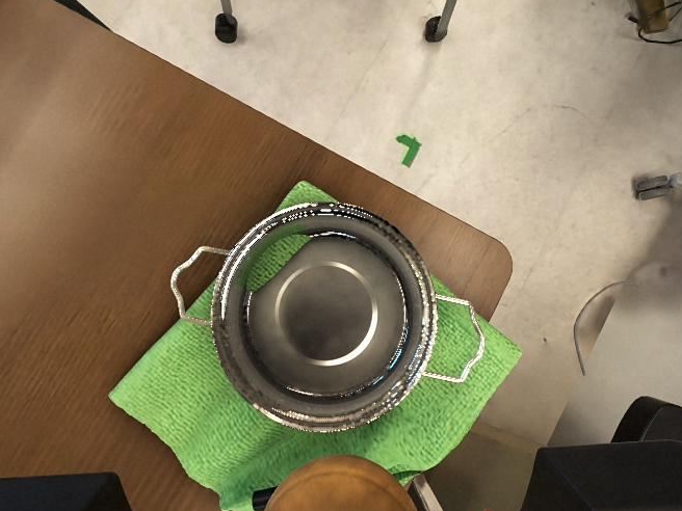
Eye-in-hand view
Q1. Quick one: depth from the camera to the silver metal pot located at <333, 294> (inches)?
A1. about 7.7in

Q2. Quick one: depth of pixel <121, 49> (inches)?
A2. about 8.3in

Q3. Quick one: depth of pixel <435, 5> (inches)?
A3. about 38.7in

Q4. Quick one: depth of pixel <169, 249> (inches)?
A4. about 8.1in

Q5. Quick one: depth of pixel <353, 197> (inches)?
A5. about 8.5in

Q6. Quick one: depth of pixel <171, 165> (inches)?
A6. about 8.2in

